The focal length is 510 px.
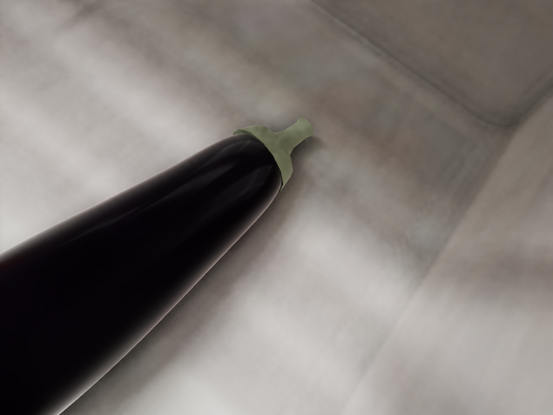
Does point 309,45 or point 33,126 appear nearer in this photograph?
point 33,126

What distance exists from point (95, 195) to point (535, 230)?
0.15 metres

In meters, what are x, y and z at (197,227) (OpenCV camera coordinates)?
(-0.024, 0.006, 0.153)

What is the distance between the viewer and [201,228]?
15.4 centimetres

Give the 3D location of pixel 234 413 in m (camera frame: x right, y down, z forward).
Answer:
(-0.014, 0.067, 0.167)

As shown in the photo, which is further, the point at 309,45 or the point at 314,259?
the point at 309,45

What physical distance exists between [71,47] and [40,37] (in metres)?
0.01

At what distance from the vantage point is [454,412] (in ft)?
0.28

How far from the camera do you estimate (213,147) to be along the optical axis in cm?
17.3

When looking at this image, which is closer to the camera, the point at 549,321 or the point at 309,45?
the point at 549,321

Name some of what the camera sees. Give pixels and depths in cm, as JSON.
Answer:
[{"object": "dark eggplant", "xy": [99, 268], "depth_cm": 13.6}]

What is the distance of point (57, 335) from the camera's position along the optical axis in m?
0.13

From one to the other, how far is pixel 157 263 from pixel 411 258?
9.7 centimetres

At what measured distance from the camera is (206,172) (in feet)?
0.53

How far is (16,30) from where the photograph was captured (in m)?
0.21

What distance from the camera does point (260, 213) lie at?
0.18m

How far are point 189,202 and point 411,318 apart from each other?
0.08m

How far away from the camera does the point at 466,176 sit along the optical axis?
0.683 feet
